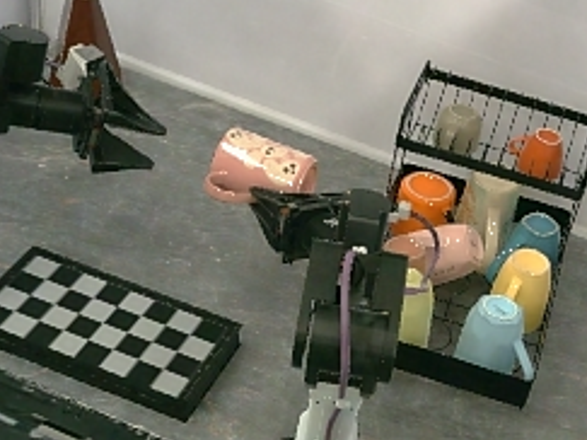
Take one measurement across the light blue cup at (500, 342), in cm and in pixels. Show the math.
Actual size: about 9.3 cm
Endpoints: (492, 369), (514, 302)
Size in the image = sqrt((514 - 492)^2 + (369 - 302)^2) = 71 px
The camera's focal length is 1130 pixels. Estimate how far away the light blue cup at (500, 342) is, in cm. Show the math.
Distance from the camera = focal length * actual size / size in the image = 1130 * 9.3 / 71 = 148.0 cm
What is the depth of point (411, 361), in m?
1.497
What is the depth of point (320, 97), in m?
1.931
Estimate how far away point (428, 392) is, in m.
1.525
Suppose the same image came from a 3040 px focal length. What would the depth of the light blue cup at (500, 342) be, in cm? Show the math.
Distance from the camera = focal length * actual size / size in the image = 3040 * 9.3 / 71 = 398.2 cm
